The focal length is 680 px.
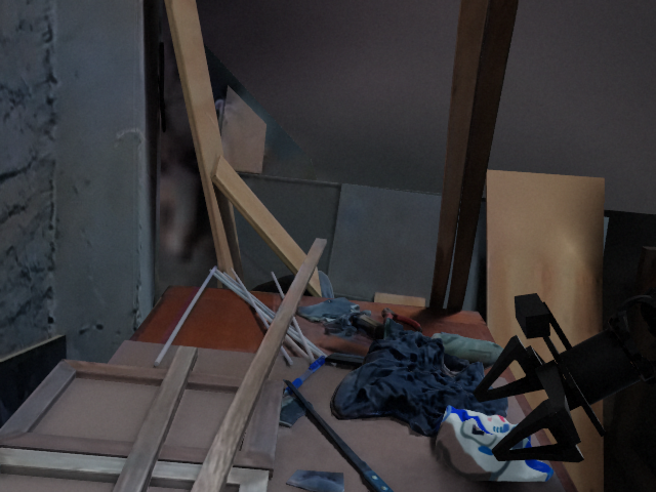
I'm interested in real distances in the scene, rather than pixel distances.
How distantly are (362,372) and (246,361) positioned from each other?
0.637ft

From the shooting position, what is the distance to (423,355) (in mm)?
966

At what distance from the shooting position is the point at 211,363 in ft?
3.253

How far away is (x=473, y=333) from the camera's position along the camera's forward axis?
1233 mm

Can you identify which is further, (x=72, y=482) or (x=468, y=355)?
(x=468, y=355)

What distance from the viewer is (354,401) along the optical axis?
2.910 feet

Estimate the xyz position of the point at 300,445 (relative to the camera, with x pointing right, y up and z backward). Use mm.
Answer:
(-32, -237, -806)

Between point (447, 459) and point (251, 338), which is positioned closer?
point (447, 459)

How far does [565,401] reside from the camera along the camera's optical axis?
621mm

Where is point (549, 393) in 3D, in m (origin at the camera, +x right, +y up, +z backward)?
(0.208, -0.138, -0.636)

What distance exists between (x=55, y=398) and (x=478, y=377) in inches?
21.66

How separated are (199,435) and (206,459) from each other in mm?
89

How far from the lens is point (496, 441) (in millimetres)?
776

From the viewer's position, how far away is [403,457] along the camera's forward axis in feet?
2.638

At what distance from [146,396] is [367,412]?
0.937 ft

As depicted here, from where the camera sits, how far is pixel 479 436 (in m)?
0.773

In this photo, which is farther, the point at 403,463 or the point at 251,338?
the point at 251,338
